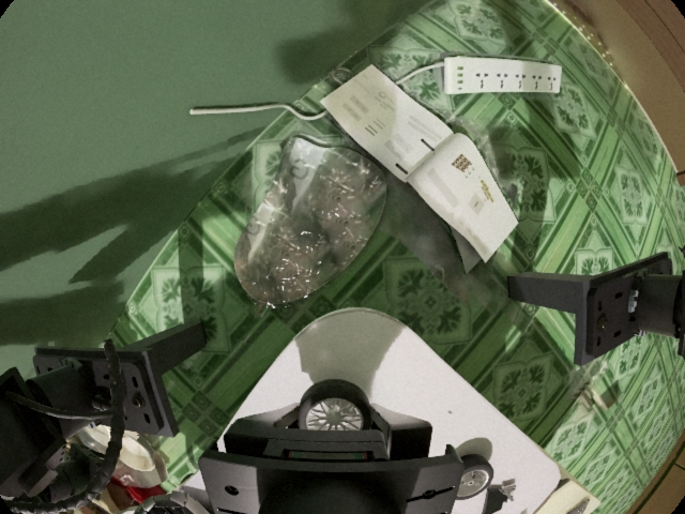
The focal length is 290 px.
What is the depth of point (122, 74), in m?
0.166
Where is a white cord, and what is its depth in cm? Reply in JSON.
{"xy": [301, 116], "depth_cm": 44.9}
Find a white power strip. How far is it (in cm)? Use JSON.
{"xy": [505, 76], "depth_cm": 43.7}
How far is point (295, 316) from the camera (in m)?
0.465
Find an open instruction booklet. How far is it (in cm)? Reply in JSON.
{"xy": [370, 100], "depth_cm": 45.1}
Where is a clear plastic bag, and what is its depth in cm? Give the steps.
Location: (283, 190)
Endpoints: (274, 308), (331, 139)
Span in the image = sqrt((331 - 274)^2 + (308 - 139)^2) = 178 px
Actual span ≈ 29.3 cm
Depth = focal length * actual span / span in the image = 290 * 29.3 / 178 = 47.7 cm
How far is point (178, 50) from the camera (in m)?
0.198
